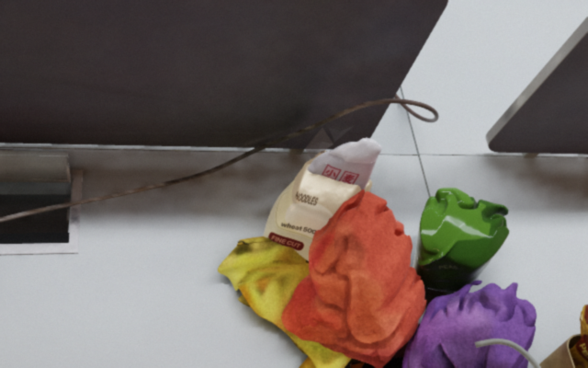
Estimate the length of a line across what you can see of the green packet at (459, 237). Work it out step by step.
Actual size ≈ 13.0 cm
Opposite edges: (440, 290), (474, 198)
Size in the image = √((474 - 440)² + (290 - 198)²) = 98 px
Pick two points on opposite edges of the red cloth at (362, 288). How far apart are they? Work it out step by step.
Actual size ≈ 18.2 cm
Opposite edges: (337, 352), (393, 213)
Size in the image = √((393 - 337)² + (352 - 213)²) = 150 px
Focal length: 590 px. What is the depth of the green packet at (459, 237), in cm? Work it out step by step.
Distance from the camera = focal length × actual size / size in the image = 590 × 13.0 / 98 = 78.3 cm
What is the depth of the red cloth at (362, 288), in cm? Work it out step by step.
Distance from the camera = focal length × actual size / size in the image = 590 × 18.2 / 150 = 71.6 cm
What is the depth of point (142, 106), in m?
0.739
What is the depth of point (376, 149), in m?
0.682
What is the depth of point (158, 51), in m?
0.659
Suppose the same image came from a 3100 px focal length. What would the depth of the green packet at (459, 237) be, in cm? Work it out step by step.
Distance from the camera = focal length × actual size / size in the image = 3100 × 13.0 / 98 = 411.2 cm
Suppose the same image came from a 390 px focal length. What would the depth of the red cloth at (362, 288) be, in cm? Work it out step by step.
Distance from the camera = focal length × actual size / size in the image = 390 × 18.2 / 150 = 47.3 cm
